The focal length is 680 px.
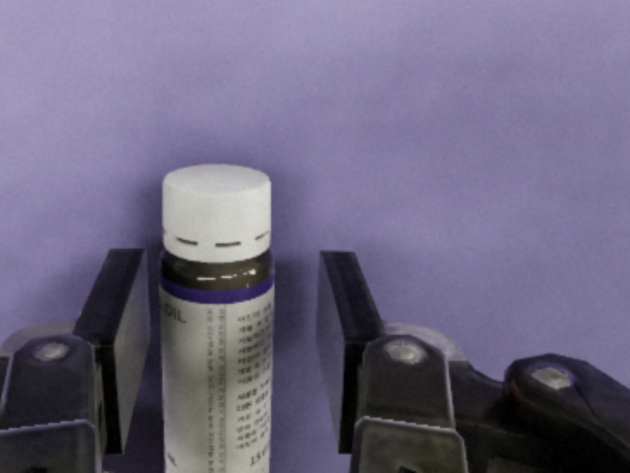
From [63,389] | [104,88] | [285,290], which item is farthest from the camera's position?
[285,290]

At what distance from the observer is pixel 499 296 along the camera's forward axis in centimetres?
16.3

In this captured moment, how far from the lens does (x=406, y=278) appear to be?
6.27 inches

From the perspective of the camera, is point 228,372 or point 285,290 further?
point 285,290

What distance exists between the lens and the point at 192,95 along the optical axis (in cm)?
13.9

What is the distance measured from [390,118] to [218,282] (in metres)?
0.051

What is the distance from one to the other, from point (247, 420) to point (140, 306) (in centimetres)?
3.4

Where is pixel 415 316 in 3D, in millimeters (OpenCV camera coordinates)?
(23, 19, 163)

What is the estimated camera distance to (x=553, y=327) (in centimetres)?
16.7

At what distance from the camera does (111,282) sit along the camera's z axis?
120 mm

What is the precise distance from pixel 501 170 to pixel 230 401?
76mm

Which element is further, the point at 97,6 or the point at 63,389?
the point at 97,6

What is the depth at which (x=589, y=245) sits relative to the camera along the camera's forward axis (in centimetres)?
16.0

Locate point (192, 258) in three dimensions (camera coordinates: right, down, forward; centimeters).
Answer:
(-2.3, 0.4, 12.7)

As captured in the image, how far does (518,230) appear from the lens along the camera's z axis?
0.157 m

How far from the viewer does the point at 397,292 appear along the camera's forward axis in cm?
16.0
